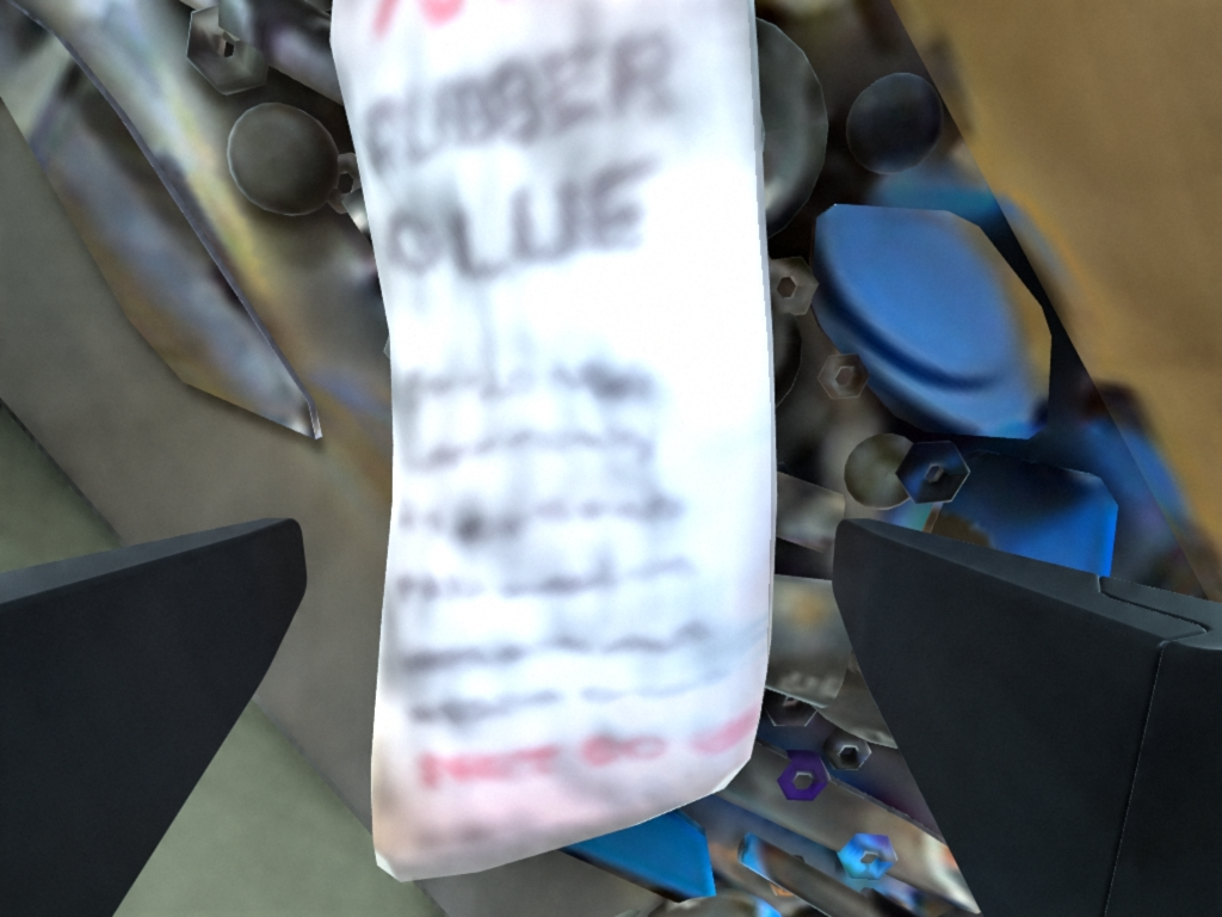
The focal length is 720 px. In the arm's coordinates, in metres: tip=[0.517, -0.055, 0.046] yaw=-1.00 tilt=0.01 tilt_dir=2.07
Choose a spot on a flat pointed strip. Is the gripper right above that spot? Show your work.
Flat pointed strip: at (183, 295)
Going straight down, the gripper lands at: (574, 526)
Offset right in the image ≈ -0.065 m
Offset up in the image ≈ 0.034 m
Image right, in the arm's axes = (cos(yaw), sin(yaw)) = (cos(-1.00), sin(-1.00)) = (0.540, -0.841)
Image up, in the arm's axes = (-sin(yaw), cos(yaw)) = (0.841, 0.540)
Move = offset right * image right + offset up * image up = -0.065 * (0.540, -0.841) + 0.034 * (0.841, 0.540) = (-0.007, 0.073) m
New position = tip + move = (0.517, -0.055) + (-0.007, 0.073) = (0.510, 0.018) m
Distance to move = sqrt((-0.007)^2 + 0.073^2) = 0.073 m
Lined up (within 0.02 m)? 0.073 >= 0.02, so no
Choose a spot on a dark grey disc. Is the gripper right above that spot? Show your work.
Dark grey disc: at (300, 167)
Going straight down, the gripper lands at: (574, 526)
Offset right in the image ≈ -0.041 m
Offset up in the image ≈ 0.053 m
Image right, in the arm's axes = (cos(yaw), sin(yaw)) = (cos(-1.00), sin(-1.00)) = (0.540, -0.841)
Image up, in the arm's axes = (-sin(yaw), cos(yaw)) = (0.841, 0.540)
Move = offset right * image right + offset up * image up = -0.041 * (0.540, -0.841) + 0.053 * (0.841, 0.540) = (0.022, 0.063) m
New position = tip + move = (0.517, -0.055) + (0.022, 0.063) = (0.539, 0.008) m
Distance to move = sqrt(0.022^2 + 0.063^2) = 0.067 m
Lined up (within 0.02 m)? 0.067 >= 0.02, so no
